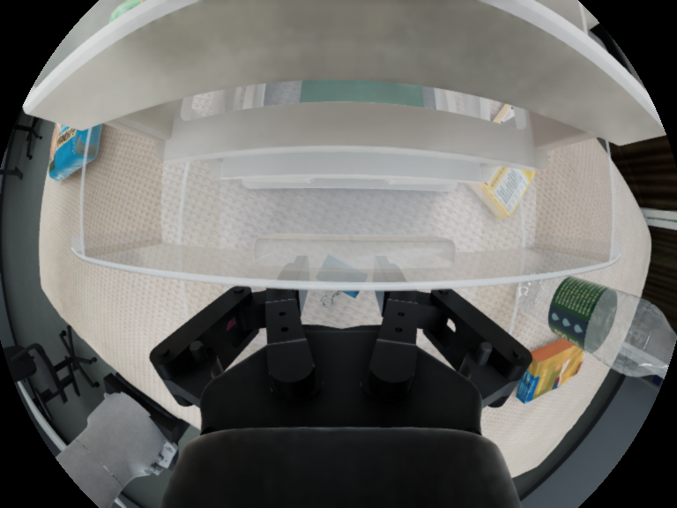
Operator: How far from the tips of my gripper is pixel (538, 403)?
[1] 0.78 m [2] 0.45 m [3] 0.26 m [4] 0.15 m
Robot: [2]
Operator: need to line the fingers up with pixel (485, 431), which way, left or right?
[1] left [2] right
Robot: [2]
Operator: Side offset from my fingertips to pixel (522, 322)?
[1] left 0.24 m [2] right 0.24 m
Robot: [2]
Operator: Would the gripper still be short of pixel (522, 322) after advancing 0.044 m in the direction it points?
[1] No [2] Yes
Robot: [2]
Operator: Camera-to-pixel (485, 431) range?
[1] 1.23 m [2] 0.57 m [3] 0.26 m [4] 2.64 m
Robot: [3]
Operator: how far is pixel (485, 431) off the gripper line vertically in the hand cam
[1] up 0.30 m [2] down 0.30 m
Robot: [2]
Operator: Based on the hand-eye camera, up or down to aim at pixel (522, 322)?
[1] up [2] down
Robot: [2]
